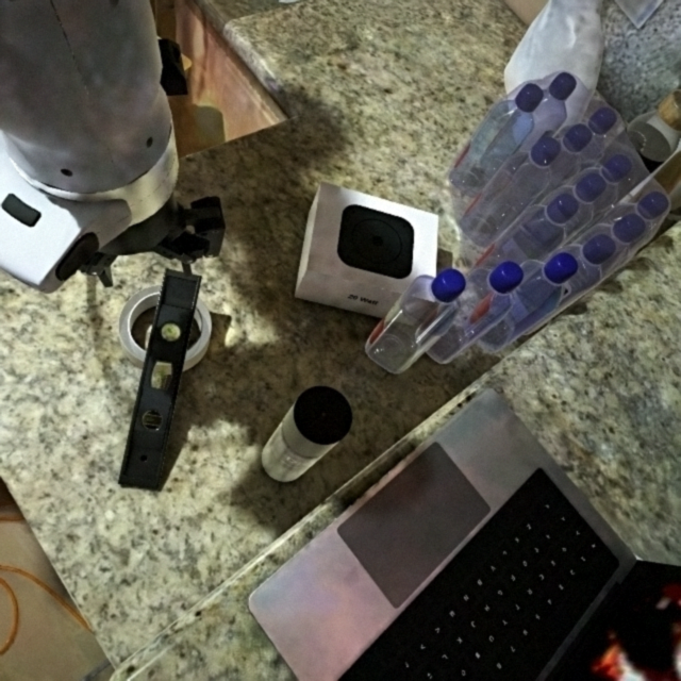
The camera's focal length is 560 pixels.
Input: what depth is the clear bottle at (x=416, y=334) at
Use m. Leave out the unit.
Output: 0.604
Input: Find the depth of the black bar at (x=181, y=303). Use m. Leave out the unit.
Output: 0.598
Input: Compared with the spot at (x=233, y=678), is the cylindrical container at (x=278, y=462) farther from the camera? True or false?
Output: true
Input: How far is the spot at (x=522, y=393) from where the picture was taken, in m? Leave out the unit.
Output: 0.599
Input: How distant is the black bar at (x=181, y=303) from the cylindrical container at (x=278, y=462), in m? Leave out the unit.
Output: 0.199
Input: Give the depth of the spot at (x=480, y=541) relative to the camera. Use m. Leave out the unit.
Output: 0.503
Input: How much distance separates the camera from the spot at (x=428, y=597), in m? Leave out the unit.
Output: 0.470
